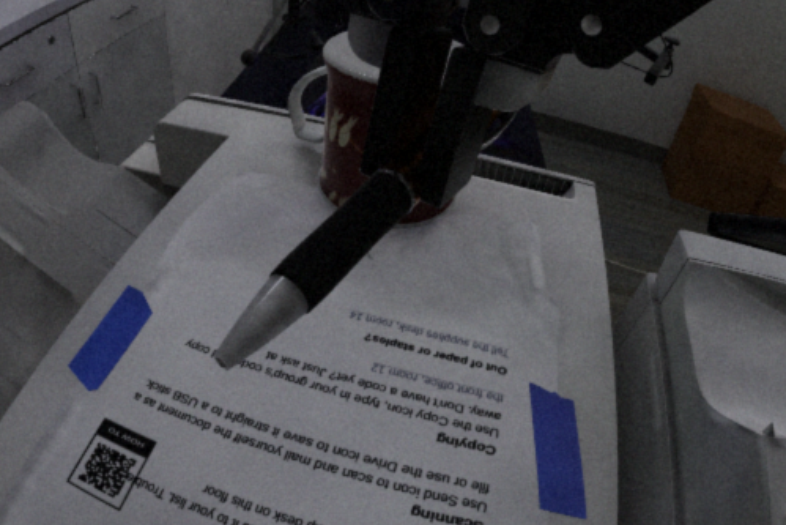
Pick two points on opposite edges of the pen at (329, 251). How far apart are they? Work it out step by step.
Actual size ≈ 1.0 cm
Edges: (311, 233), (349, 271)
Size in the image = √((349 − 311)² + (271 − 233)²) = 54 px
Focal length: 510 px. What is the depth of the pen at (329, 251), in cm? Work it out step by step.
Distance = focal length × actual size / size in the image = 510 × 1.0 / 54 = 9.4 cm
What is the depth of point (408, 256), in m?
0.284
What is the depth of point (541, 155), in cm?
86.1
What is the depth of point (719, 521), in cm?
13.6
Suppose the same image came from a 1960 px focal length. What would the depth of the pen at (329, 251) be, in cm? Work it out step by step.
Distance = focal length × actual size / size in the image = 1960 × 1.0 / 54 = 36.3 cm
